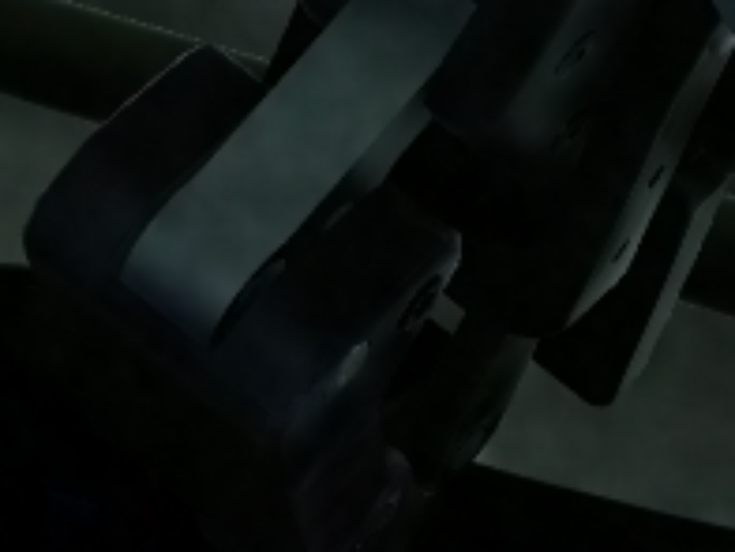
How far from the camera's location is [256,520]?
440mm

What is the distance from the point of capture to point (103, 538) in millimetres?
610

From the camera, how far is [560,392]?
25.49 inches

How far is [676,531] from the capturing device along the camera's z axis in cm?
53.3

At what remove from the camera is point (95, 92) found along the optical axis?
2.095ft

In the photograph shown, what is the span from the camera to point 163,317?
0.407 m

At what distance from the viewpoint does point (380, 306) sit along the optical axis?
0.408 m

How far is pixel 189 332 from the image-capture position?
16.14 inches

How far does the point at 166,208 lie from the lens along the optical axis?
1.341ft
